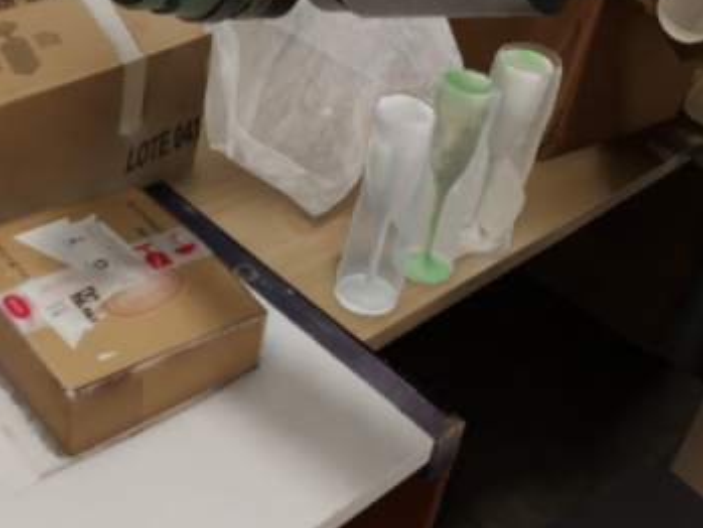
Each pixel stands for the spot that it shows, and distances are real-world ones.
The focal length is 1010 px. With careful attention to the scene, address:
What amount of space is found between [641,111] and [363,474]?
2.412ft

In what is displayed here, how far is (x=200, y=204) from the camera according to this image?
1.060 metres

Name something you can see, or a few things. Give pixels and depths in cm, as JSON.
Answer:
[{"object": "clear flute glass", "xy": [403, 138], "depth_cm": 84.4}, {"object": "small flat brown parcel", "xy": [53, 289], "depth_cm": 79.5}]

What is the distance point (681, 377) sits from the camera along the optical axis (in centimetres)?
224.7

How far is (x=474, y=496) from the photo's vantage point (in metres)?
1.890

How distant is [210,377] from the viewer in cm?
82.9

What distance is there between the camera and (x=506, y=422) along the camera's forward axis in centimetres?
205.4

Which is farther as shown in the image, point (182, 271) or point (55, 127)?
point (55, 127)

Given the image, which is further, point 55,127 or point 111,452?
point 55,127

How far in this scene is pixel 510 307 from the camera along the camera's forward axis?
7.694 feet

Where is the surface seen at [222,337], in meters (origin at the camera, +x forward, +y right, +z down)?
(0.805, -0.103, 0.058)

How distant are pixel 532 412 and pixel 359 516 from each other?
1151 millimetres

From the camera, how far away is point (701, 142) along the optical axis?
53.23 inches

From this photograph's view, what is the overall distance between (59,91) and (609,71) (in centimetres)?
65.7

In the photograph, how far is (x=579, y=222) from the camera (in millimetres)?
1173

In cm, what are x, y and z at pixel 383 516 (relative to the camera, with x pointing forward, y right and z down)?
(96.8, 3.0, 23.7)

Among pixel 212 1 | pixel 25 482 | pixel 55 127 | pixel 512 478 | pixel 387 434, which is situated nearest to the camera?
pixel 212 1

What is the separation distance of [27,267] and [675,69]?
88.3cm
